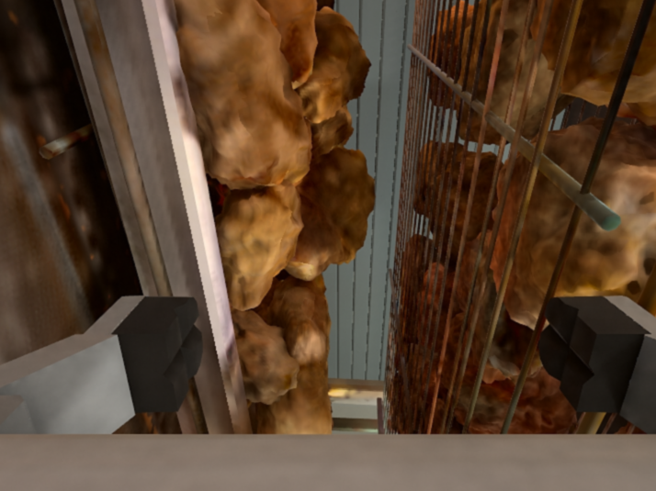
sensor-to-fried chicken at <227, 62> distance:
104 mm
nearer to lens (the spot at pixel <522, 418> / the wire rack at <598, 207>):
The wire rack at <598, 207>
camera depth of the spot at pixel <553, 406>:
231 mm
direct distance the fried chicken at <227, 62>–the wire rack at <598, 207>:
95 mm
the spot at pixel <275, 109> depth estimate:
119 mm
